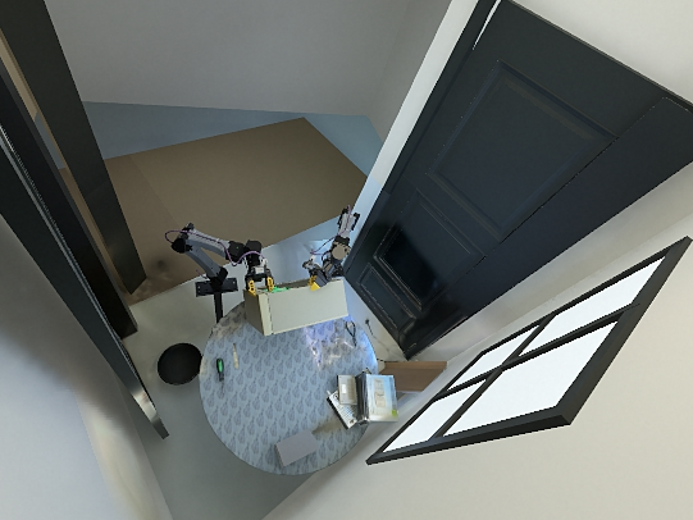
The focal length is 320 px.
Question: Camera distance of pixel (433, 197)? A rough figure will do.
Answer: 6 feet.

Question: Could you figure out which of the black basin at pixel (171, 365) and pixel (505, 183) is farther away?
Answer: The black basin at pixel (171, 365).

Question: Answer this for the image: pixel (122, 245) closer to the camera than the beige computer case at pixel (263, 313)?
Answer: No.

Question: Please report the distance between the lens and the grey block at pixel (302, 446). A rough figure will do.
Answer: 4 feet.

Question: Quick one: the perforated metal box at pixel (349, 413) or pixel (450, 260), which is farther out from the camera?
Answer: Pixel (450, 260).

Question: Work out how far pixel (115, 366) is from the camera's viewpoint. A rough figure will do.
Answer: 3 feet.

